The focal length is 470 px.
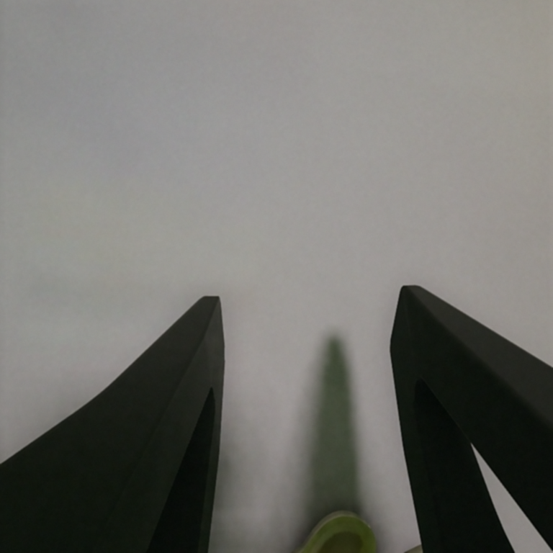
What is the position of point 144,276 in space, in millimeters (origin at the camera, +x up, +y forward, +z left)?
(0, 116, 32)

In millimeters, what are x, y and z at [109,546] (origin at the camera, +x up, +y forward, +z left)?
(-18, 31, 11)

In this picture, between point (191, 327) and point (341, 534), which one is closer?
point (191, 327)

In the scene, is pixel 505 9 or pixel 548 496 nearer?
pixel 548 496

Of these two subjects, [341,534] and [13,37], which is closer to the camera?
[341,534]

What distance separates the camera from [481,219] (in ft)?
0.386

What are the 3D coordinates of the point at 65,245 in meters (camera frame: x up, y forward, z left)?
(0.008, 0.117, 0.052)

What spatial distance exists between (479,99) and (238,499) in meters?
0.115

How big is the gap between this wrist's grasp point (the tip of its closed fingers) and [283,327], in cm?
3.3

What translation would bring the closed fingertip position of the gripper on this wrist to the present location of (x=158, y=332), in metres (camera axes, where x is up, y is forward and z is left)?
(-0.006, 0.033, 0.033)

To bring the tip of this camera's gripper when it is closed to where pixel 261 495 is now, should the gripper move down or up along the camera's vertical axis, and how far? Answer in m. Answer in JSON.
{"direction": "down", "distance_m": 0.041}

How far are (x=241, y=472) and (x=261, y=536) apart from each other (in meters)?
0.014

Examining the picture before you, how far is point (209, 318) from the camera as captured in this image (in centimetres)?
6.6

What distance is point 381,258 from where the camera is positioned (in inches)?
4.57

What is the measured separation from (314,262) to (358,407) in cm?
3.6

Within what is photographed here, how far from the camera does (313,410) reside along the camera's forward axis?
0.110 meters

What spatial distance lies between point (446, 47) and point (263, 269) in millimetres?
77

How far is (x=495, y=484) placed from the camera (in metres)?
0.107

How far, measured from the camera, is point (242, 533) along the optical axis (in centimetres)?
10.5

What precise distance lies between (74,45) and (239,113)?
0.159 ft

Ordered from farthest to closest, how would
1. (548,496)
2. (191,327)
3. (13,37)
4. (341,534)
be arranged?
(13,37) → (341,534) → (191,327) → (548,496)

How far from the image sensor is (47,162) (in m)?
0.121

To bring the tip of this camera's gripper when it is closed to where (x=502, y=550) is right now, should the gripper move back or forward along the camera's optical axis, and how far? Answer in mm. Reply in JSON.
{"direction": "back", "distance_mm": 22}

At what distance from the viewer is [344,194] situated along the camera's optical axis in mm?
119

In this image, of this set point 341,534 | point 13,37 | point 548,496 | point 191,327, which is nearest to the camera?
point 548,496

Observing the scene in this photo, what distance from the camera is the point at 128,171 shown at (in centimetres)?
12.0

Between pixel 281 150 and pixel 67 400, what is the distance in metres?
0.080
